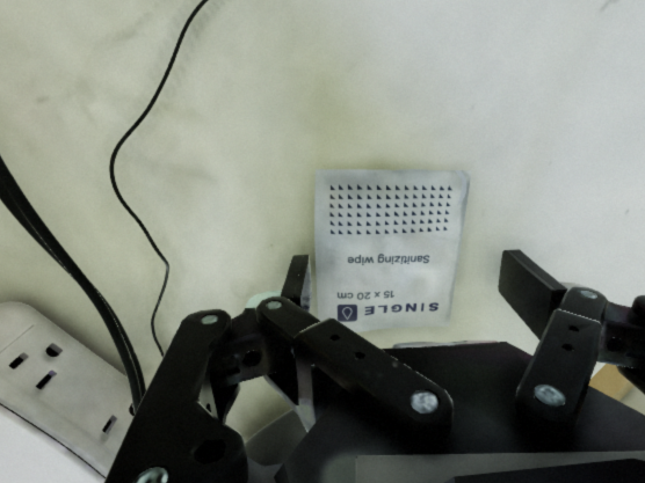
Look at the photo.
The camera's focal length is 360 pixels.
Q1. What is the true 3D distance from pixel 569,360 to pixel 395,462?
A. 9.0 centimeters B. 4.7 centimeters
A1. B

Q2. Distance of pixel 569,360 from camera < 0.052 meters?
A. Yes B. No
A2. B

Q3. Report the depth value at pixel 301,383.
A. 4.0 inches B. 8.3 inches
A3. A

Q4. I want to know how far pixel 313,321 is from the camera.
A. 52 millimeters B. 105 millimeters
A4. B

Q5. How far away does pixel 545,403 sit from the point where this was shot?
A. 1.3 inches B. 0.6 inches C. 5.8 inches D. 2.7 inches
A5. D

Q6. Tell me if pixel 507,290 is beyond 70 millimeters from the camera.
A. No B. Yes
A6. B

